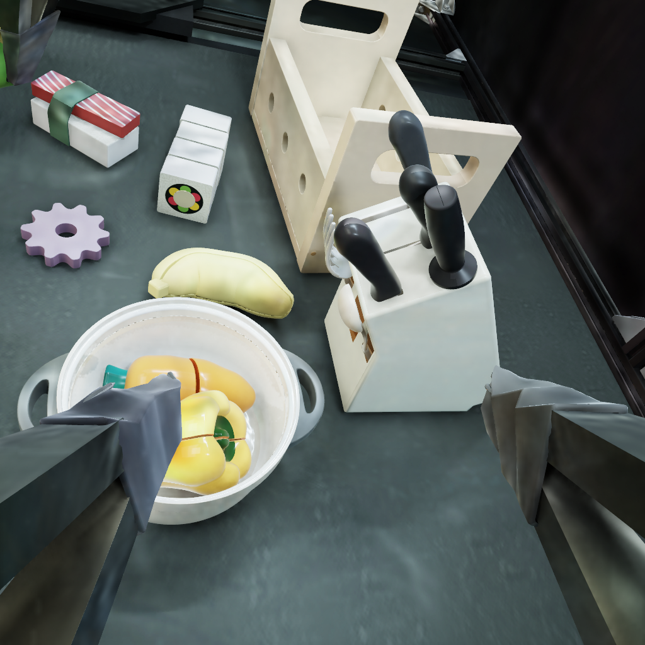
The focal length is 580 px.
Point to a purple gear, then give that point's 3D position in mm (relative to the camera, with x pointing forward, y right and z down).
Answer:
[88,238], at (385, -157, -56)

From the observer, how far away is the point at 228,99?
1.798 ft

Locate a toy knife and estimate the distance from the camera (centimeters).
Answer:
(352, 240), 24.4 centimeters

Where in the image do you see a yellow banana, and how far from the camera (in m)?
[211,269], 0.367 m

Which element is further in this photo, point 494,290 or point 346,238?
point 494,290

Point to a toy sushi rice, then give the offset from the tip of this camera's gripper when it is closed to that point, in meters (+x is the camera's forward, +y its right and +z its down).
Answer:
[111,143], offset (0.308, -0.160, -0.146)

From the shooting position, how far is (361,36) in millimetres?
506

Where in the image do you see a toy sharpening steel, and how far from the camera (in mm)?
(445, 275), 276 mm

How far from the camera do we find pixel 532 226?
0.562m

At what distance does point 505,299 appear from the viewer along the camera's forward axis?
48.4 centimetres

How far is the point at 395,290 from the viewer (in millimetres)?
279

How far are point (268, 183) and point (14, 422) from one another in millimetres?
276

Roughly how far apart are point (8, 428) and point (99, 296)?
101mm

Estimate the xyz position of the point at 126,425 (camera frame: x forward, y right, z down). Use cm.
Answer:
(9.4, -3.2, 1.7)

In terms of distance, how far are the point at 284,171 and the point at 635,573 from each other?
413mm

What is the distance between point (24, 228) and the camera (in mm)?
375

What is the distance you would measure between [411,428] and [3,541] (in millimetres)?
331

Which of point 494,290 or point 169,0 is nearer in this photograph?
point 494,290

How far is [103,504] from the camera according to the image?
0.319 feet

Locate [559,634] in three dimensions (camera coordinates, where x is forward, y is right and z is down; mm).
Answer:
(321, 132, 174)

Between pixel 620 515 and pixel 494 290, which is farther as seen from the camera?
pixel 494 290

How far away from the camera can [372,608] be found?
30.2cm

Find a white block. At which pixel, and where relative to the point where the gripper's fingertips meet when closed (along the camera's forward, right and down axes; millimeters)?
(208, 136), offset (320, -90, -156)
